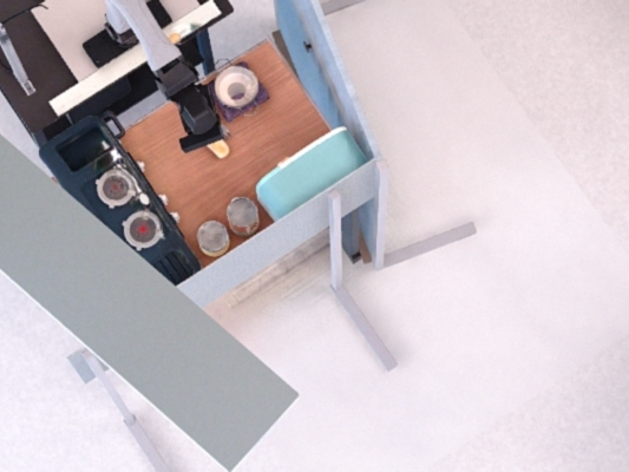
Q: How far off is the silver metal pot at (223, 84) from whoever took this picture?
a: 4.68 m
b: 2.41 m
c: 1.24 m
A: a
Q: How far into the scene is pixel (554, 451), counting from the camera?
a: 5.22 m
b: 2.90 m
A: a
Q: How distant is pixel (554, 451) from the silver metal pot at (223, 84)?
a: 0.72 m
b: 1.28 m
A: b
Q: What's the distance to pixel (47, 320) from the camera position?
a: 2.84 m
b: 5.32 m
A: b
